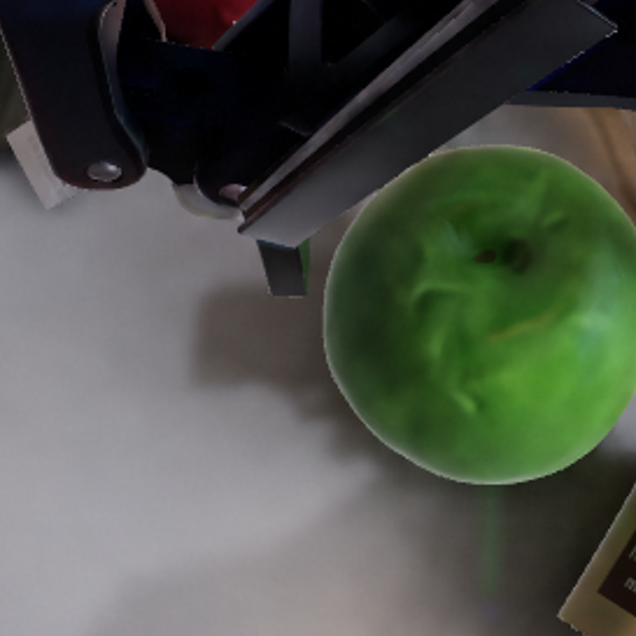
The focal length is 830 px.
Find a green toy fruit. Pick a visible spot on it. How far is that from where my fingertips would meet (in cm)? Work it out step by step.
Where the fingertips would meet: pixel (511, 283), depth ≈ 17.1 cm
Green toy fruit: pixel (553, 336), depth ≈ 15.4 cm
Forward = object depth - fingertip depth = 15.4 - 17.1 = -1.7 cm
Right of the fingertips ≈ 0.4 cm
Down from the fingertips ≈ 1.2 cm
Distance = √(forward² + right² + down²) = √((-1.7)² + 0.4² + 1.2²) = 2.1 cm
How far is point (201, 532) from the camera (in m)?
0.215
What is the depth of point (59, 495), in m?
0.220
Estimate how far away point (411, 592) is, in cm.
20.7
